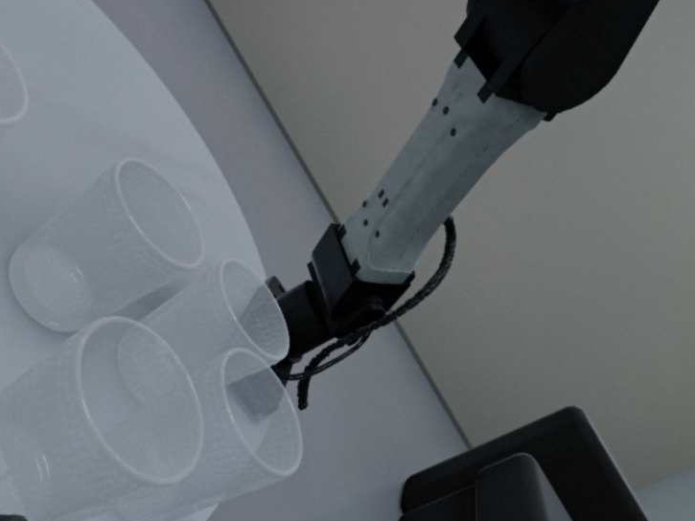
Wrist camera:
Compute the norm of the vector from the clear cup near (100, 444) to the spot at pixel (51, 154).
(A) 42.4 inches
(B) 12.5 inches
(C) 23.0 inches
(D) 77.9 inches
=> (B)
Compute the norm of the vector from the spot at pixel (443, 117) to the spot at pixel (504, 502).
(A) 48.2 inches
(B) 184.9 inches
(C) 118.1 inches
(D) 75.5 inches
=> (A)
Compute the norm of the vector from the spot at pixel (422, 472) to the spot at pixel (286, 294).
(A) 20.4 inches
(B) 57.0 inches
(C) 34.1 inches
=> (B)
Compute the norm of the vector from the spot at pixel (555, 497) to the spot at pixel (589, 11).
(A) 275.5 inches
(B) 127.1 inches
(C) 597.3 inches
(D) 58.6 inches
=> (D)
